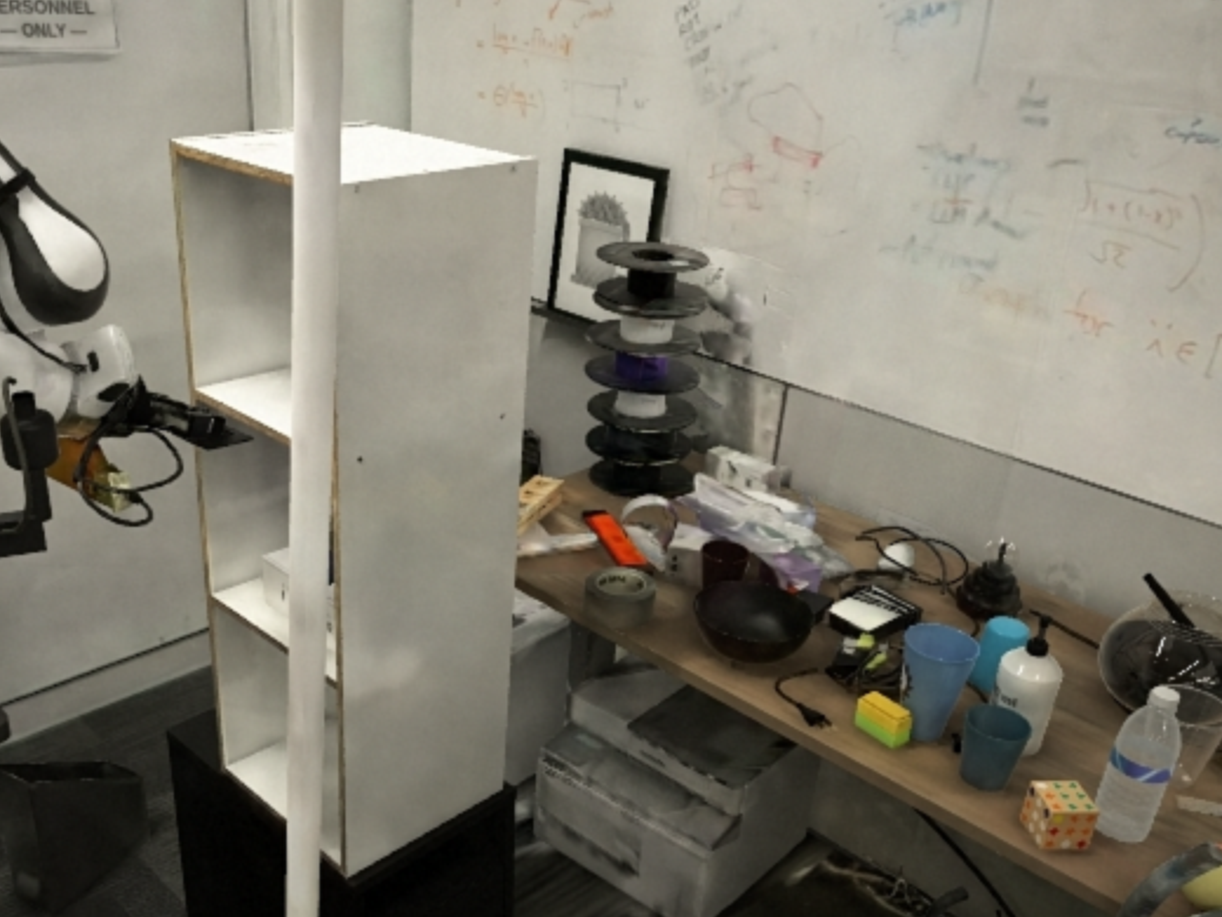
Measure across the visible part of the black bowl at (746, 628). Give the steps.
True size ≈ 17.8 cm
Opposite edges: (695, 623), (815, 623)
Size in the image = 815 - 695 = 120 px
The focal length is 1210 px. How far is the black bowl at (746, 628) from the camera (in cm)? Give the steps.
Distance = focal length * true size / size in the image = 1210 * 17.8 / 120 = 179.5 cm
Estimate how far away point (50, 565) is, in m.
2.704
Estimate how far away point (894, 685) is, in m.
1.648
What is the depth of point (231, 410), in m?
1.476
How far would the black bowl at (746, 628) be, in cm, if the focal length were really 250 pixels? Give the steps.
Distance = focal length * true size / size in the image = 250 * 17.8 / 120 = 37.1 cm
